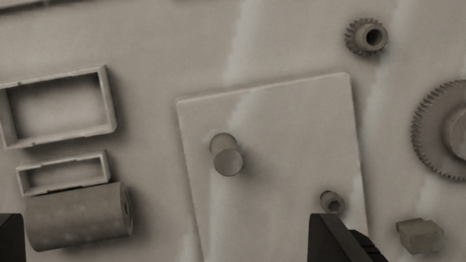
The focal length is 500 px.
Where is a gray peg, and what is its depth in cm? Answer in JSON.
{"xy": [220, 149], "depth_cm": 26.7}
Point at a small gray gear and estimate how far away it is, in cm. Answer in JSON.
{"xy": [380, 39], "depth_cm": 28.8}
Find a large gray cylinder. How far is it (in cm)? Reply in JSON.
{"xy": [53, 213], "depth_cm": 29.2}
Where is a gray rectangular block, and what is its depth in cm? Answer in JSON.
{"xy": [419, 234], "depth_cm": 30.2}
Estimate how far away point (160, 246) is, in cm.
32.9
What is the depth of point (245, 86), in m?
0.310
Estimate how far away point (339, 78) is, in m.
0.296
